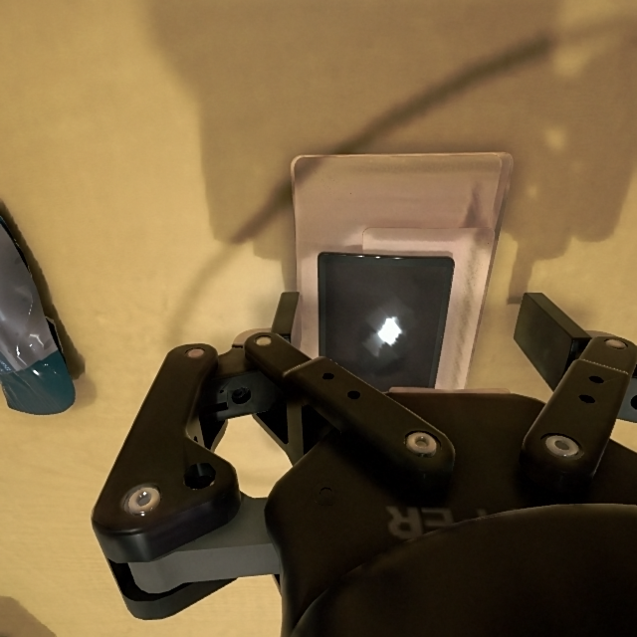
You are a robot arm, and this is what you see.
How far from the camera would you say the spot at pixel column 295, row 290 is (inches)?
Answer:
6.8 in
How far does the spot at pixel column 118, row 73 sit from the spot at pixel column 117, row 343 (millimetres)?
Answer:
112 mm
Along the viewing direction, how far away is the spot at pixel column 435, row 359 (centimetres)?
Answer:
16.8 cm
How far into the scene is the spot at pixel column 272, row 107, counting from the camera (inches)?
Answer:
5.5 in
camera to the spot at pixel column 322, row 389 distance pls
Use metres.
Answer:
0.089 m
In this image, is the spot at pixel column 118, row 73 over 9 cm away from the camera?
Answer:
Yes
